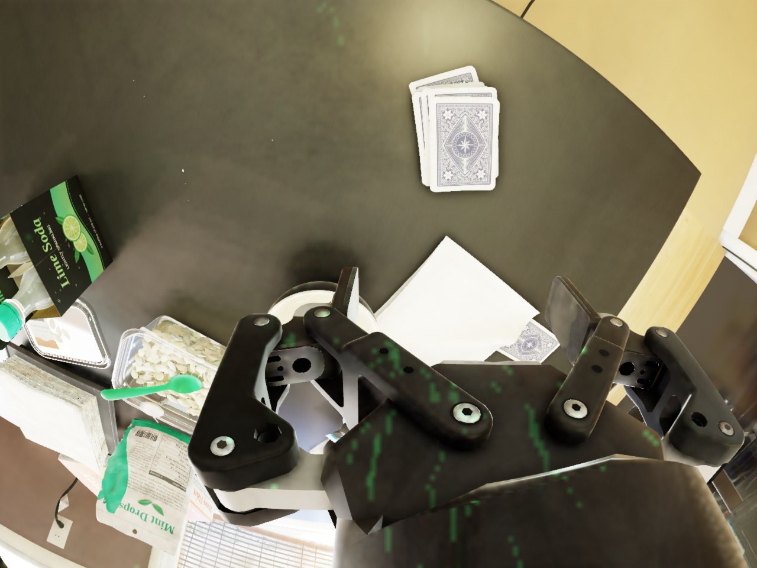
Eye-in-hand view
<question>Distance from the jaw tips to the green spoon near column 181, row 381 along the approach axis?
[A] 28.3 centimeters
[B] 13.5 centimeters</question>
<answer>[B]</answer>
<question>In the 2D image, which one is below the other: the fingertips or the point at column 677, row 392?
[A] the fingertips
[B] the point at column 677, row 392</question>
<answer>[B]</answer>
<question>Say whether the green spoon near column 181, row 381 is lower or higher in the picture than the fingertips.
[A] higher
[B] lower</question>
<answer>[B]</answer>
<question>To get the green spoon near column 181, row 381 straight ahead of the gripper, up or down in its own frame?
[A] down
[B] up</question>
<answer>[A]</answer>
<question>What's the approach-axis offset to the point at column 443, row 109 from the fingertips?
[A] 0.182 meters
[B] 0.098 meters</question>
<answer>[A]</answer>
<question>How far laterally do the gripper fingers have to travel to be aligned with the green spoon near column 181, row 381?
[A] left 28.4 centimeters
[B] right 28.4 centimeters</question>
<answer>[A]</answer>
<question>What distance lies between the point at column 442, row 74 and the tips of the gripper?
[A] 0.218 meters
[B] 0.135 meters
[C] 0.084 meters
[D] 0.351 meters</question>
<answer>[A]</answer>
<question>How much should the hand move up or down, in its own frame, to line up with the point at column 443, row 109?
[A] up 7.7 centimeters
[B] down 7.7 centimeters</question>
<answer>[A]</answer>
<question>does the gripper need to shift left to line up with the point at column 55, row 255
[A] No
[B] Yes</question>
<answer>[B]</answer>
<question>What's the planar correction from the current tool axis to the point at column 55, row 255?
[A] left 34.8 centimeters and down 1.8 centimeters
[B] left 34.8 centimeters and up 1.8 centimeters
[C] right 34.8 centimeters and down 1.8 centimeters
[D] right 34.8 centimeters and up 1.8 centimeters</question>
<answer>[A]</answer>
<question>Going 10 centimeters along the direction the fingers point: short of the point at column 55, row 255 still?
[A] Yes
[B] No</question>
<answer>[B]</answer>
